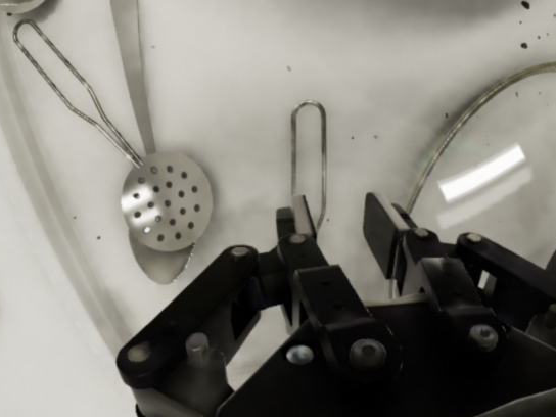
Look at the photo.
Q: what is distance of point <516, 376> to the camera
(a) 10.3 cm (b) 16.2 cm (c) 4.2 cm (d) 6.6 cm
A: (d) 6.6 cm
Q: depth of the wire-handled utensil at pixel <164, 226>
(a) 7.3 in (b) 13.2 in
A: (a) 7.3 in
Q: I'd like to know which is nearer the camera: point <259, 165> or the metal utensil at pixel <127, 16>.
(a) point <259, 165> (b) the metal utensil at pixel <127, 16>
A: (b) the metal utensil at pixel <127, 16>
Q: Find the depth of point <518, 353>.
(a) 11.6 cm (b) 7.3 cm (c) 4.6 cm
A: (b) 7.3 cm
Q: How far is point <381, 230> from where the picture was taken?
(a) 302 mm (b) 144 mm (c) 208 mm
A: (b) 144 mm
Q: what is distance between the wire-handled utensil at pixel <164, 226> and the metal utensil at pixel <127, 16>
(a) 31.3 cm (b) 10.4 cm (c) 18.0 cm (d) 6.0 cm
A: (b) 10.4 cm
